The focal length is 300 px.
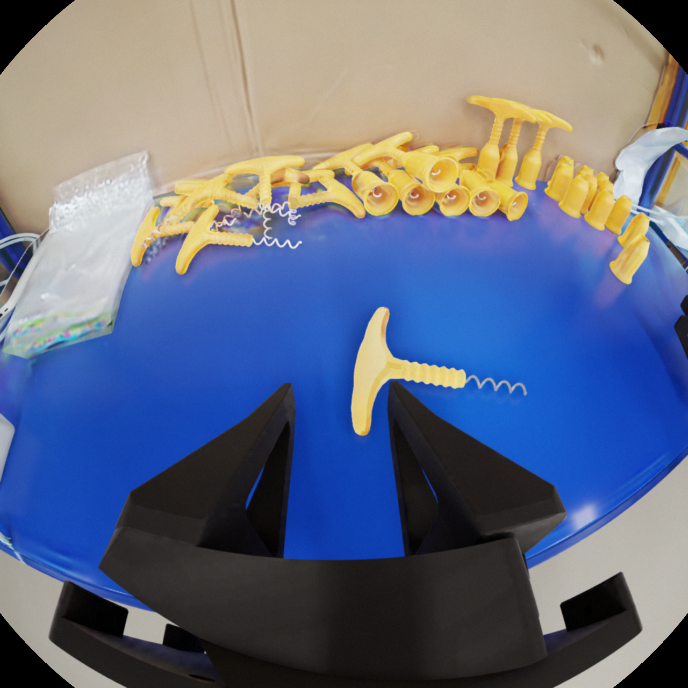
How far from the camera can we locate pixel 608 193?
0.24 m

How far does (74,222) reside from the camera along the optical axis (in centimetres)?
26.8

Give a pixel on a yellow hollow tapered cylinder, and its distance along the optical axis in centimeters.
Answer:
(574,197), 26.8 centimeters

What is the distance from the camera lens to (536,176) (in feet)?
0.98

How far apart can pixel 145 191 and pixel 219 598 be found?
0.41m

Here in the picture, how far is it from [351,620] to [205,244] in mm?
272

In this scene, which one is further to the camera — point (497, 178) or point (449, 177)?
point (497, 178)

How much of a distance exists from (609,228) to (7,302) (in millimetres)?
781

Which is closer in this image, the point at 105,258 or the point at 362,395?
the point at 362,395

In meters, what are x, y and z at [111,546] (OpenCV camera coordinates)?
(-0.039, 0.034, 0.031)

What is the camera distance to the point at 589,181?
261 mm

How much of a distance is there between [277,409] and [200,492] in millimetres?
42

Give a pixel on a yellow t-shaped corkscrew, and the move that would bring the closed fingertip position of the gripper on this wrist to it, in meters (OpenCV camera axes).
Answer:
(386, 366), offset (0.024, -0.007, 0.047)

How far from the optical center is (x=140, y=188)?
281 millimetres

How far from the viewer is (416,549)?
0.08m

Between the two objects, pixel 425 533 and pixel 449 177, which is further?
pixel 449 177

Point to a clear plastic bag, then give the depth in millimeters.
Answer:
(55, 311), 195 millimeters

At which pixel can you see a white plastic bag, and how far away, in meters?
(628, 178), 0.293 meters

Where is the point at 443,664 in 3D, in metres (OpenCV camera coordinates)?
(0.013, 0.041, 0.021)

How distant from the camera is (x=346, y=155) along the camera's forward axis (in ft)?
0.96

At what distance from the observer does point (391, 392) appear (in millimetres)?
110
